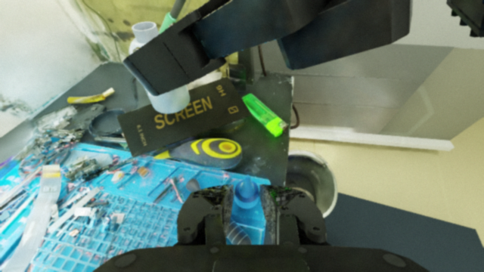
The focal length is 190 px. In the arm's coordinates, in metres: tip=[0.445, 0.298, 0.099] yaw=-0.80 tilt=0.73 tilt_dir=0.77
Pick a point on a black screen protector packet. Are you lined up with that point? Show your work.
Black screen protector packet: pixel (197, 117)
Where the gripper would land if it went straight down: (246, 197)
Offset right in the image ≈ -0.059 m
Offset up in the image ≈ 0.091 m
Image right, in the arm's axes = (cos(yaw), sin(yaw)) = (cos(-0.80), sin(-0.80)) = (0.697, -0.717)
Image up, in the arm's axes = (-sin(yaw), cos(yaw)) = (0.717, 0.697)
Move = offset right × image right + offset up × image up = -0.059 × (0.697, -0.717) + 0.091 × (0.717, 0.697) = (0.024, 0.106) m
New position = tip + move = (0.445, 0.298) + (0.024, 0.106) = (0.469, 0.404) m
Length of the move = √(0.024² + 0.106²) = 0.109 m
Lined up (within 0.02 m)? 0.109 ≥ 0.02, so no
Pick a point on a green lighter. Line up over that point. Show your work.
Green lighter: pixel (274, 121)
Where the gripper would land if it went straight down: (246, 197)
Offset right in the image ≈ 0.040 m
Offset up in the image ≈ 0.101 m
Image right, in the arm's axes = (cos(yaw), sin(yaw)) = (cos(-0.80), sin(-0.80)) = (0.697, -0.717)
Image up, in the arm's axes = (-sin(yaw), cos(yaw)) = (0.717, 0.697)
Move = offset right × image right + offset up × image up = 0.040 × (0.697, -0.717) + 0.101 × (0.717, 0.697) = (0.100, 0.042) m
New position = tip + move = (0.445, 0.298) + (0.100, 0.042) = (0.545, 0.340) m
Length of the move = √(0.100² + 0.042²) = 0.108 m
Lined up already (within 0.02 m)? 0.108 ≥ 0.02, so no
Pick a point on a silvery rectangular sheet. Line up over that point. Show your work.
Silvery rectangular sheet: pixel (46, 122)
Where the gripper would land if it went straight down: (246, 197)
Offset right in the image ≈ -0.280 m
Offset up in the image ≈ 0.110 m
Image right, in the arm's axes = (cos(yaw), sin(yaw)) = (cos(-0.80), sin(-0.80)) = (0.697, -0.717)
Image up, in the arm's axes = (-sin(yaw), cos(yaw)) = (0.717, 0.697)
Move = offset right × image right + offset up × image up = -0.280 × (0.697, -0.717) + 0.110 × (0.717, 0.697) = (-0.116, 0.277) m
New position = tip + move = (0.445, 0.298) + (-0.116, 0.277) = (0.329, 0.575) m
Length of the move = √((-0.116)² + 0.277²) = 0.300 m
Lined up already (within 0.02 m)? 0.300 ≥ 0.02, so no
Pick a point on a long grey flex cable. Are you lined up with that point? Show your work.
Long grey flex cable: pixel (48, 182)
Where the gripper would land if it went straight down: (246, 197)
Offset right in the image ≈ -0.200 m
Offset up in the image ≈ 0.011 m
Image right, in the arm's axes = (cos(yaw), sin(yaw)) = (cos(-0.80), sin(-0.80)) = (0.697, -0.717)
Image up, in the arm's axes = (-sin(yaw), cos(yaw)) = (0.717, 0.697)
Move = offset right × image right + offset up × image up = -0.200 × (0.697, -0.717) + 0.011 × (0.717, 0.697) = (-0.132, 0.151) m
New position = tip + move = (0.445, 0.298) + (-0.132, 0.151) = (0.313, 0.449) m
Length of the move = √((-0.132)² + 0.151²) = 0.201 m
Lined up (within 0.02 m)? 0.201 ≥ 0.02, so no
